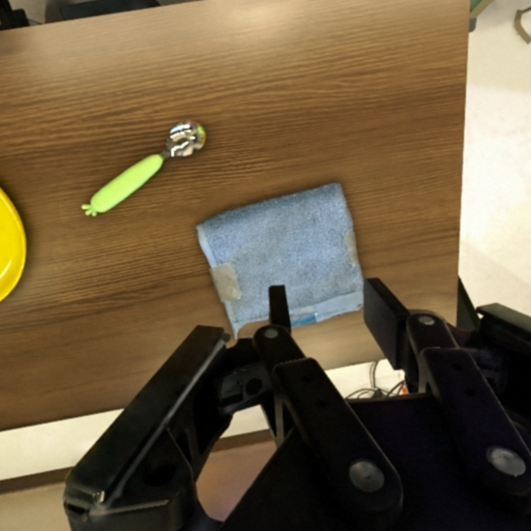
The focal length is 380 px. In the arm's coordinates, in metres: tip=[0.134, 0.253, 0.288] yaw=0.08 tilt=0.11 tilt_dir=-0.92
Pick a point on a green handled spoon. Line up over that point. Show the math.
Green handled spoon: pixel (185, 144)
Spot straight below the gripper: (265, 176)
Gap right in the picture ~ -0.079 m
Gap up in the picture ~ 0.040 m
Picture right, in the arm's axes = (cos(yaw), sin(yaw)) = (cos(0.08), sin(0.08)) = (0.997, 0.080)
Picture up, in the arm's axes = (-sin(yaw), cos(yaw)) = (-0.080, 0.997)
Move = gap right * picture right + gap up * picture up = -0.079 * (0.997, 0.080) + 0.040 * (-0.080, 0.997) = (-0.082, 0.034) m
Target = tip + move = (0.134, 0.253) + (-0.082, 0.034) = (0.052, 0.287) m
Length of the move = sqrt((-0.082)**2 + 0.034**2) = 0.089 m
Lined up to begin with (within 0.02 m)? 0.089 >= 0.02, so no
